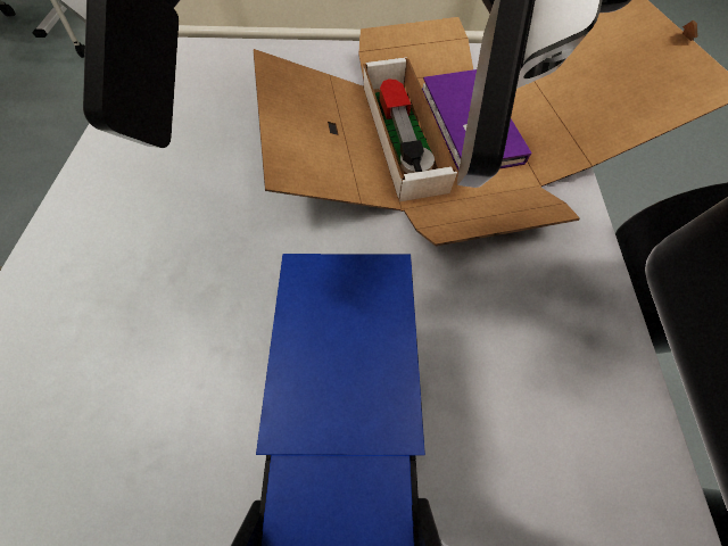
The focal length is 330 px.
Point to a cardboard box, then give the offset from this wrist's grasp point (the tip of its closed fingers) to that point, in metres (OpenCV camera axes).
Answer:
(437,179), offset (0.082, -0.200, 0.176)

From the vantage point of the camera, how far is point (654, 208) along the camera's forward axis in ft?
0.979

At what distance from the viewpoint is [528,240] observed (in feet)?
1.070

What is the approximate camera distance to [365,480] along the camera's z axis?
133 mm

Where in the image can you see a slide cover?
(325, 366)

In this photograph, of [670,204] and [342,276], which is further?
[670,204]

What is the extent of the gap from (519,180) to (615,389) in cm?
21.8

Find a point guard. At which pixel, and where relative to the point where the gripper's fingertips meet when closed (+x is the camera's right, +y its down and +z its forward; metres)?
[388, 93], offset (0.038, -0.317, 0.237)

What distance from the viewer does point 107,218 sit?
342 mm

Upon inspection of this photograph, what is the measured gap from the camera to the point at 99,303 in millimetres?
300

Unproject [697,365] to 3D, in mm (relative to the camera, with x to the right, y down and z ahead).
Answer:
(228, 63, 224)

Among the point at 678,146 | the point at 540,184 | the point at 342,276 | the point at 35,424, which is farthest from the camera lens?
the point at 678,146

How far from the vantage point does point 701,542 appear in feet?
0.722

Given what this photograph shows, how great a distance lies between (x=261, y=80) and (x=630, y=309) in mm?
422

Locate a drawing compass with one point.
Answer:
[405, 131]

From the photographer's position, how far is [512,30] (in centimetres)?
6.2

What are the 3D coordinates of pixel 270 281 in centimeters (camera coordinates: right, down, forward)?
(-8.8, 0.8, 30.9)

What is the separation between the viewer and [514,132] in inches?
14.38

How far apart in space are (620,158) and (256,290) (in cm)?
166.7

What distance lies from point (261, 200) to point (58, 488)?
11.10 inches

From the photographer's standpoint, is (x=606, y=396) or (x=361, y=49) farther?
(x=361, y=49)
